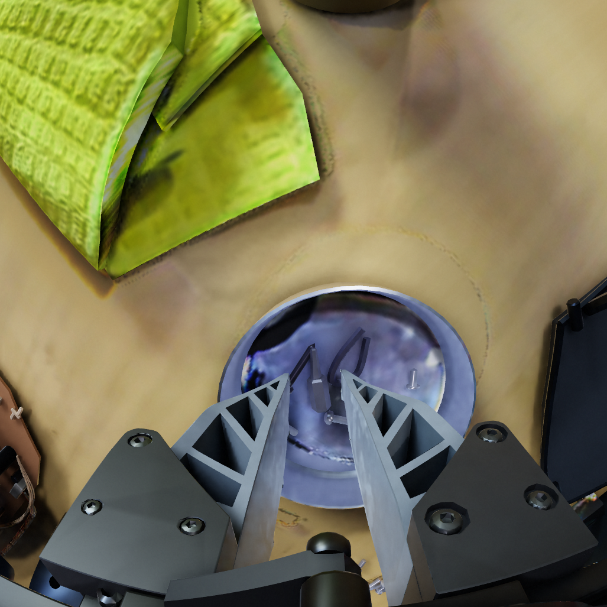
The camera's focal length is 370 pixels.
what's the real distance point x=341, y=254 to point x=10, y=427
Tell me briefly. Best guess: 182mm.
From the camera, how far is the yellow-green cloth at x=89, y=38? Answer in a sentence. It's 83mm away.
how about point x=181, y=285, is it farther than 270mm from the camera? No
